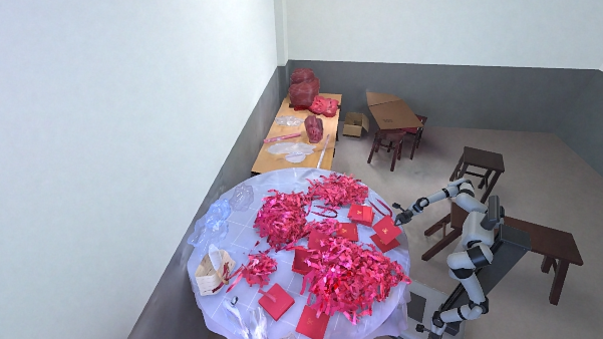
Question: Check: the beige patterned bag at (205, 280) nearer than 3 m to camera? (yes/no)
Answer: yes

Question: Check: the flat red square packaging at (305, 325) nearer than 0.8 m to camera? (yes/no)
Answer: no

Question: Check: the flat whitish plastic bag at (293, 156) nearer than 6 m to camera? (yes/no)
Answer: yes

